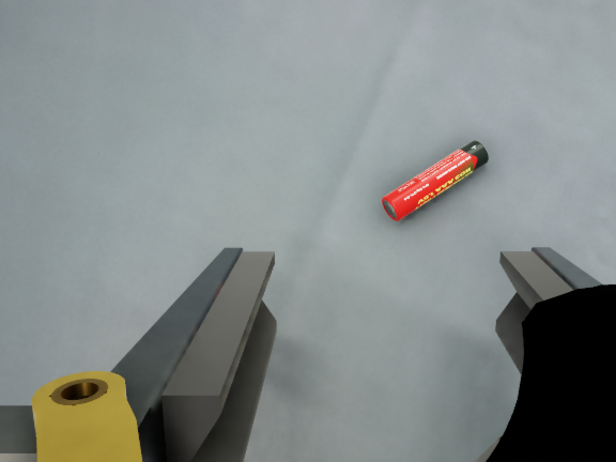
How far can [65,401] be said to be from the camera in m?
0.07

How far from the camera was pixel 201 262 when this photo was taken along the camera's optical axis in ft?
0.74

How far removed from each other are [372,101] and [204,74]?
0.07 meters

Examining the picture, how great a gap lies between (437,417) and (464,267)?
5.4 centimetres

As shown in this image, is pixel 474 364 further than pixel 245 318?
Yes

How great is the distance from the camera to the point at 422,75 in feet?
0.84

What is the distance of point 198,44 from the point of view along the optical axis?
0.26 m

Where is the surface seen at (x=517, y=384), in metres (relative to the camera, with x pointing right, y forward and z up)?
(0.070, 0.207, -0.052)

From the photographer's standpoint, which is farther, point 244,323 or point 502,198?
point 502,198

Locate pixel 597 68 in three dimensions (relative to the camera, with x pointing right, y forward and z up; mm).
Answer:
(121, 256, 68)

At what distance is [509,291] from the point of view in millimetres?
219

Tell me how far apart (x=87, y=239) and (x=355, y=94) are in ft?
0.38

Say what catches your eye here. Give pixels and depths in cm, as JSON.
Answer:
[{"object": "red battery", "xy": [447, 172], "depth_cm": 22.6}]

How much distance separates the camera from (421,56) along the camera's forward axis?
0.848 feet

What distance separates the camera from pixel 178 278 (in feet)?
0.73

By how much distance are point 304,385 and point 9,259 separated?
4.45 inches

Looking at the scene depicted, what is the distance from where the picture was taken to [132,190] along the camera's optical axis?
0.774 feet

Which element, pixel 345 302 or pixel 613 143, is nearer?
pixel 345 302
